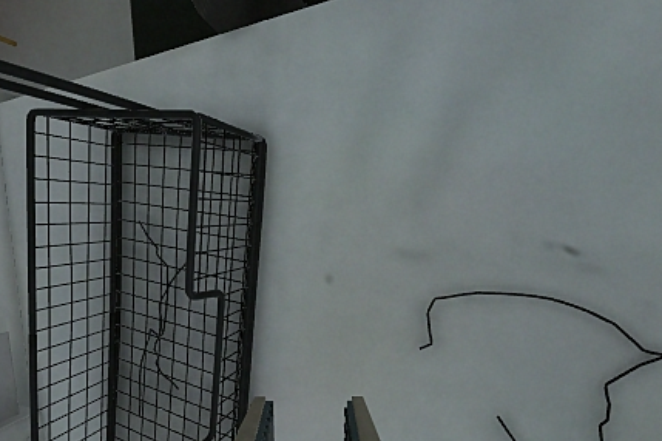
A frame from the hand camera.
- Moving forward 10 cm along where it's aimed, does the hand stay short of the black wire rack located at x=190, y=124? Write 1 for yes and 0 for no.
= 0
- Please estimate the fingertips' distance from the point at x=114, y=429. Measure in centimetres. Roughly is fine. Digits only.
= 22
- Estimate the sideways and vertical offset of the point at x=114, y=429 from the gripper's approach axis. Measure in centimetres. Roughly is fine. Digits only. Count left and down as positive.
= (15, 9)
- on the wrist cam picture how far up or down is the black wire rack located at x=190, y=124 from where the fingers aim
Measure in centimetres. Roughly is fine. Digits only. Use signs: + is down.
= -12
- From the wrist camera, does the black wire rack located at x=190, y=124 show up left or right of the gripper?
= left
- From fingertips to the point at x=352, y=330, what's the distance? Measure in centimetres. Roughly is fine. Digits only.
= 7
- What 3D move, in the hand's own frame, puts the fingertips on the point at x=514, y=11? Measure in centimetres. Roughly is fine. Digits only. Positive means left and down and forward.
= (-9, -16, 4)
